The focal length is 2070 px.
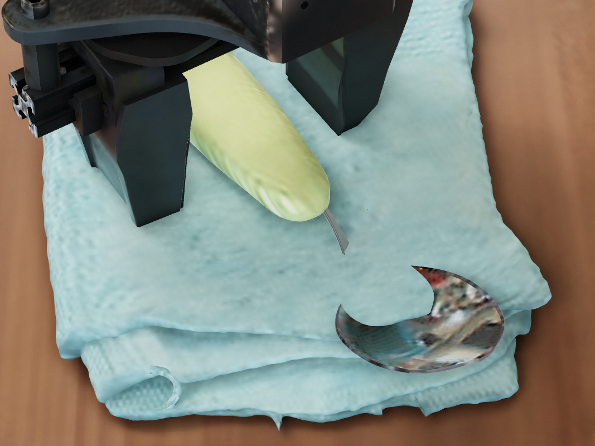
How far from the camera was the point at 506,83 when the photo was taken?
48.3 cm

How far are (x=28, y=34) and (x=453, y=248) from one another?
10.4 centimetres

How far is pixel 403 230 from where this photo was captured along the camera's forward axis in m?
0.440

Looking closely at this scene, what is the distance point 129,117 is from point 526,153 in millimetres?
106

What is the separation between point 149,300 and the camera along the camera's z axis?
1.392 ft

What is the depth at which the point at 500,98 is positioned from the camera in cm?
48.0

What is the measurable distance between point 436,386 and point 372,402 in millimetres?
14

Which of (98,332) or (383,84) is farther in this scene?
(383,84)

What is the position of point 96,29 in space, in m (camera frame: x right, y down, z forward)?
(-0.038, -0.036, 0.390)

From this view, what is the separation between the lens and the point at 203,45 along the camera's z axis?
1.314ft

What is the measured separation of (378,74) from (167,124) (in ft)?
0.194

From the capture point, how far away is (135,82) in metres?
0.402

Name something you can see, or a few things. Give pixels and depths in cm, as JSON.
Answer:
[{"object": "spoon", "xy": [223, 101], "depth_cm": 44.9}]

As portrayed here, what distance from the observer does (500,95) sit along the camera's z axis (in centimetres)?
48.1

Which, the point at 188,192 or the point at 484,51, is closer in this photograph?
the point at 188,192

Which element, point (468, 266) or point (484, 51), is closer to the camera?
point (468, 266)

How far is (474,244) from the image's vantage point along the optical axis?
43.7 centimetres

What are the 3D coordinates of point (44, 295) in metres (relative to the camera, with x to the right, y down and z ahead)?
(-0.054, 0.015, 0.441)
